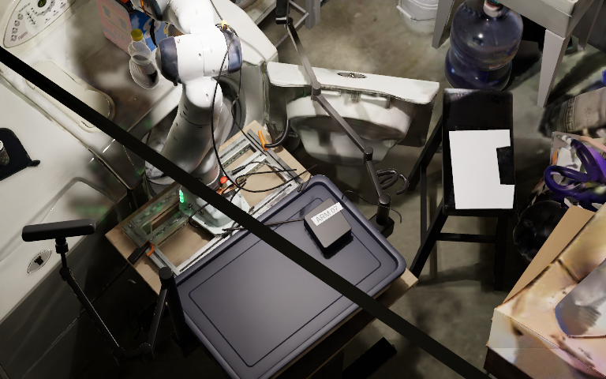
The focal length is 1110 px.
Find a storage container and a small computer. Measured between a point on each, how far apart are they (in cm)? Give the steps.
Storage container: at (312, 327), depth ≈ 304.0 cm
Small computer: at (323, 220), depth ≈ 313.1 cm
Offset across the image ≈ 29.0 cm
Depth offset = 313.1 − 304.0 = 9.1 cm
Straight-line distance = √(offset across the image² + depth offset²) = √(29.0² + 9.1²) = 30.4 cm
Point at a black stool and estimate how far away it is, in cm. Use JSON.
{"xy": [473, 114], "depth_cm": 369.8}
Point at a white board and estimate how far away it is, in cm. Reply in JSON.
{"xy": [481, 191], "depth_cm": 355.3}
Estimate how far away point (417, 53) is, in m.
4.629
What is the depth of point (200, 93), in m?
2.762
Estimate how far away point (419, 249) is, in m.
3.935
